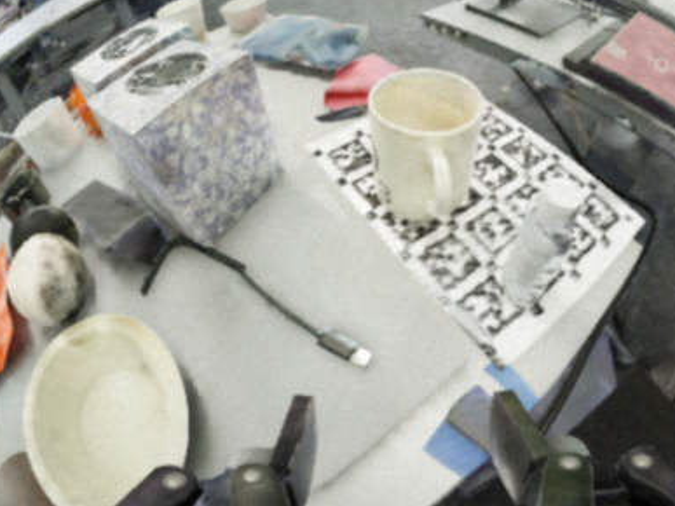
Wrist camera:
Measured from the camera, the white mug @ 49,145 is 36cm away.
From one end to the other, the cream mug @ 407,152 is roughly 12cm.
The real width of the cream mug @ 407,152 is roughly 8cm.
